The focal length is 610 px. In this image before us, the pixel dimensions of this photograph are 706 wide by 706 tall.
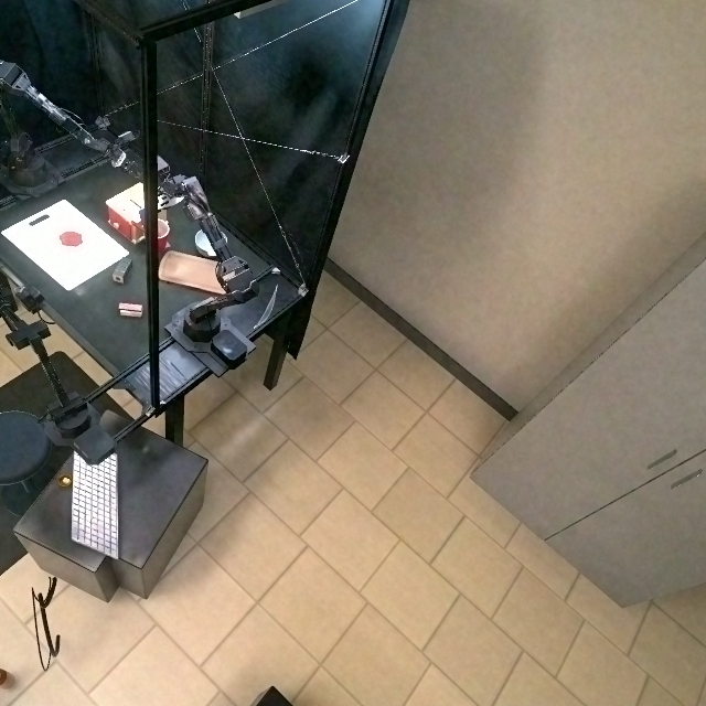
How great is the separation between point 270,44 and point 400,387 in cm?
184.2

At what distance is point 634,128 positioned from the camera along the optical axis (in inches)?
79.11

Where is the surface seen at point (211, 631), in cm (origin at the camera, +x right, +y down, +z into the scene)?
(-55.2, 108.4, 235.7)

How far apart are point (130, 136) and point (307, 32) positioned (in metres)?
0.869

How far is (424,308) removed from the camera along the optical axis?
10.371 feet

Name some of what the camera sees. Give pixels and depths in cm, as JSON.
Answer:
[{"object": "keyboard", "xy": [104, 480], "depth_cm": 205.3}, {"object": "white cutting board", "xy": [66, 217], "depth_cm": 229.9}]

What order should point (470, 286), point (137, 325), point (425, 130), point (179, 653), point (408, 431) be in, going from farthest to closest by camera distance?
1. point (408, 431)
2. point (470, 286)
3. point (425, 130)
4. point (179, 653)
5. point (137, 325)

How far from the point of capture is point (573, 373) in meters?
2.332

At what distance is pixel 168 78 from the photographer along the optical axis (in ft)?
7.157

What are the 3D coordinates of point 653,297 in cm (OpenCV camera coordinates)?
(96.9, -18.0, 195.2)

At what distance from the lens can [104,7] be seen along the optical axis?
37.36 inches

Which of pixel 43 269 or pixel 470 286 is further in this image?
pixel 470 286

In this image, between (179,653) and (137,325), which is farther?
(179,653)

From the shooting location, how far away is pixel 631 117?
1.996m

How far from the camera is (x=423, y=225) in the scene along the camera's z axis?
283.7 centimetres

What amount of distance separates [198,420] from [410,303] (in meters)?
1.241

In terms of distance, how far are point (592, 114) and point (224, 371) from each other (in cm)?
153.7

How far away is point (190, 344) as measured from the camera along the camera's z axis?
210.2 cm
